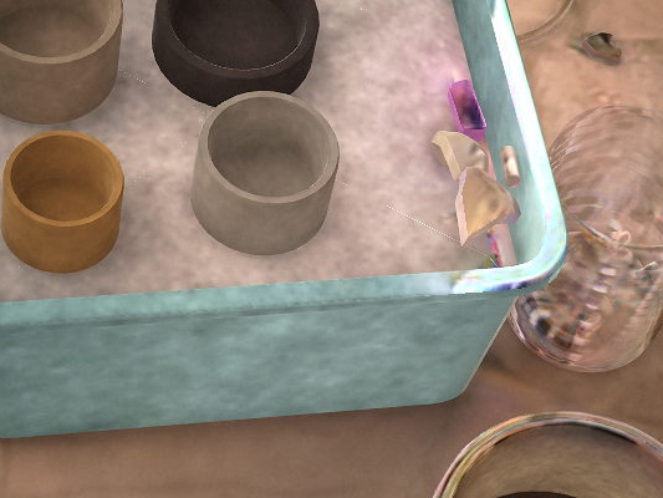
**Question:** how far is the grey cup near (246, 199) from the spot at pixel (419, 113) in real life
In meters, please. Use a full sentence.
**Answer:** The straight-line distance between the spot at pixel (419, 113) and the grey cup near (246, 199) is 0.15 metres.

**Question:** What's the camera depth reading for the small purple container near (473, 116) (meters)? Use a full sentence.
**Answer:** Relative to the camera, the small purple container near (473, 116) sits at a depth of 1.27 metres.

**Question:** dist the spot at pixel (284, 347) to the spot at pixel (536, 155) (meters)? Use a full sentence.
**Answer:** The actual distance between the spot at pixel (284, 347) and the spot at pixel (536, 155) is close to 0.17 metres.

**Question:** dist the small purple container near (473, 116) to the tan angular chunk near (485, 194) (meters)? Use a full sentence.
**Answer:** Measured in 3D, the distance from the small purple container near (473, 116) to the tan angular chunk near (485, 194) is 0.08 metres.

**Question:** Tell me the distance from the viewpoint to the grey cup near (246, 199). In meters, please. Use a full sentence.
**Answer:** The grey cup near (246, 199) sits 1.18 metres from the camera.

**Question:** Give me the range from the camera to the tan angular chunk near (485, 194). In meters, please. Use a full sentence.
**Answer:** In camera coordinates, the tan angular chunk near (485, 194) has a depth of 1.21 metres.

